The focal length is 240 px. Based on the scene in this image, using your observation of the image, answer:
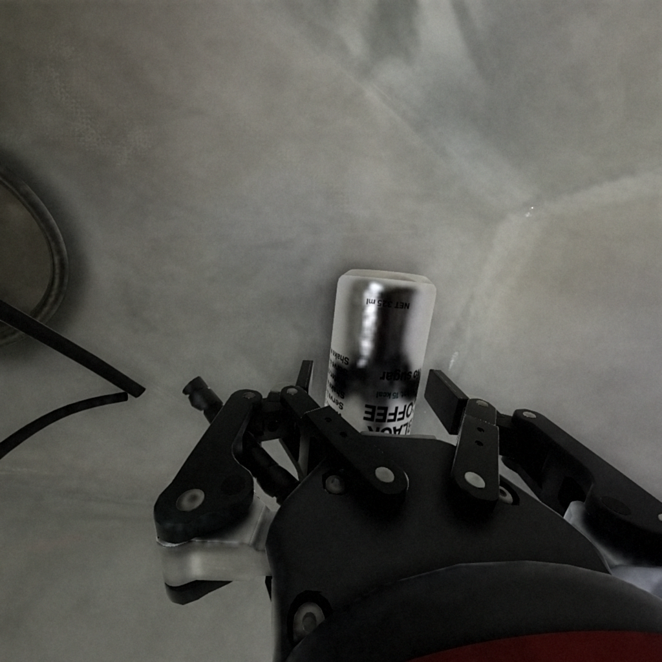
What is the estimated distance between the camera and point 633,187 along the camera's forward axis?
0.453ft

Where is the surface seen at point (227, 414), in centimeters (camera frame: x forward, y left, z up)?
(9.0, 3.8, -3.1)

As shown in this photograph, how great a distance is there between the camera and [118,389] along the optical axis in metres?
0.147

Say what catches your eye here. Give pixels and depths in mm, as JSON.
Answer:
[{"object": "silver can", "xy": [373, 310], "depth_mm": 121}]

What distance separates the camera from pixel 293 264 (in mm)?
158

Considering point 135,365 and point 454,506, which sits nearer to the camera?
point 454,506

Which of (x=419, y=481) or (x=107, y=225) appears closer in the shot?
(x=419, y=481)

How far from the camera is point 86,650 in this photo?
9.7cm

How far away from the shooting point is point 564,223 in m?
0.167

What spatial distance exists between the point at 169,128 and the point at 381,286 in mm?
137

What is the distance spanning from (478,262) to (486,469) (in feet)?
0.563

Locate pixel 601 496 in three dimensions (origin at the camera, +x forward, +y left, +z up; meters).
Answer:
(0.070, -0.078, -0.048)

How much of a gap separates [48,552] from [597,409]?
0.920 ft

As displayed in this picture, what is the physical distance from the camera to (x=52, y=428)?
140 millimetres

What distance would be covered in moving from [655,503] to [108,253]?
0.238 meters

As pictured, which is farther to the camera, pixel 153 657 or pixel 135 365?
pixel 135 365

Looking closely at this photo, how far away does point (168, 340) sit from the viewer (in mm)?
149

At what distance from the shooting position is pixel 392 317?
0.395 feet
